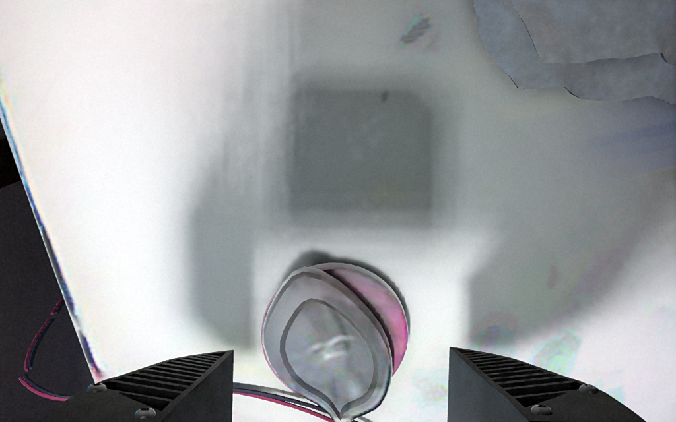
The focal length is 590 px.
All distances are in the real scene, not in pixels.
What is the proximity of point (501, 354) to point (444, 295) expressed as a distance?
1.20 inches

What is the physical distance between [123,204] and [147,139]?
0.93 inches

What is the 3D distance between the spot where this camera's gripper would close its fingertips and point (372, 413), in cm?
4.6

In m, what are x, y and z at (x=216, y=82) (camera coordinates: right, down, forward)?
(-0.038, -0.040, 0.185)

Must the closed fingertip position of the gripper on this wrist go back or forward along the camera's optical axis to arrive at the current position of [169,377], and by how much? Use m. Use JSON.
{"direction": "back", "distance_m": 0.037}

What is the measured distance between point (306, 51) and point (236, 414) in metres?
0.13

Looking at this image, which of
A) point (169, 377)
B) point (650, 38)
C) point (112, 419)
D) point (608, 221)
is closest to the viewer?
point (112, 419)

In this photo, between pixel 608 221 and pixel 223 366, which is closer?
pixel 223 366

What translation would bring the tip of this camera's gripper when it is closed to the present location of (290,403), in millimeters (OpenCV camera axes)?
(-17, 16, 34)

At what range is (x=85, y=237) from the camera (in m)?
0.20

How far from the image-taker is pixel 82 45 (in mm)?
182

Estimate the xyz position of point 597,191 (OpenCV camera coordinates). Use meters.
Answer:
(0.085, -0.006, 0.194)

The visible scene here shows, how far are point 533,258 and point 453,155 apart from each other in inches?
1.79

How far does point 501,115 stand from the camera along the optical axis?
18.8 centimetres

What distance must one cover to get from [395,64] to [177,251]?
9.4cm

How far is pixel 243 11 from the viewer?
0.591 ft

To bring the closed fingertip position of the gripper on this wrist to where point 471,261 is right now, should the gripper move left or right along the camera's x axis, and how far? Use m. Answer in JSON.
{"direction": "right", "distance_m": 0.044}

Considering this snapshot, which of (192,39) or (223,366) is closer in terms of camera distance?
(223,366)

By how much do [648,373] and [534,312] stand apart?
0.160 feet

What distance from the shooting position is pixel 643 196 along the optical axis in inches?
7.67

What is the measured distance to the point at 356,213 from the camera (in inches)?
7.71

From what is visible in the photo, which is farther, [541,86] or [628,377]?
[628,377]

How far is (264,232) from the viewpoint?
0.647 ft

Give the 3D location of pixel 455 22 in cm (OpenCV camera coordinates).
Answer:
(3.6, -5.8, 18.1)

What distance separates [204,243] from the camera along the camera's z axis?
19.8cm

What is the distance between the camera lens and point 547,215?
196 millimetres

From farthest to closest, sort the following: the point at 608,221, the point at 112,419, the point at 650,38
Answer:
the point at 608,221 → the point at 650,38 → the point at 112,419
